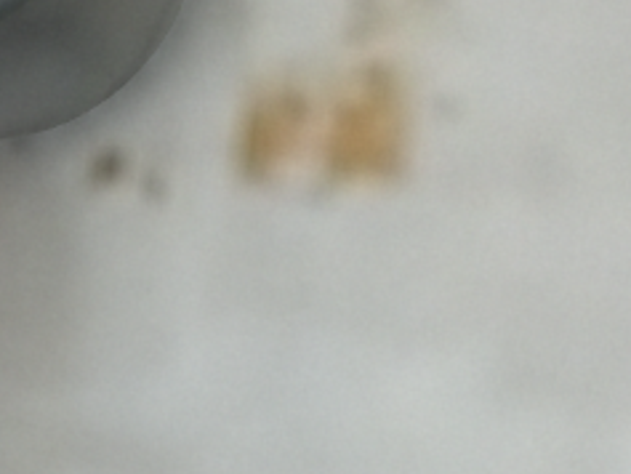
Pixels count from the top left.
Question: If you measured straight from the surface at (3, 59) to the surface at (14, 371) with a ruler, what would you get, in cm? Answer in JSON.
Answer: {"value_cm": 5.0}

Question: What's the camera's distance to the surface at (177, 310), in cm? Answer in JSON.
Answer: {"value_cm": 18.2}

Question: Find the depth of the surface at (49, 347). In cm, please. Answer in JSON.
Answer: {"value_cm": 18.2}

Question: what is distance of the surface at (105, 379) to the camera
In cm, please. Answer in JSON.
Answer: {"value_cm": 18.2}

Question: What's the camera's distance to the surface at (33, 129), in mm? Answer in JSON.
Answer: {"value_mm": 180}

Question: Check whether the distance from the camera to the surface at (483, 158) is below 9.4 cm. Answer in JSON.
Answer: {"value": false}

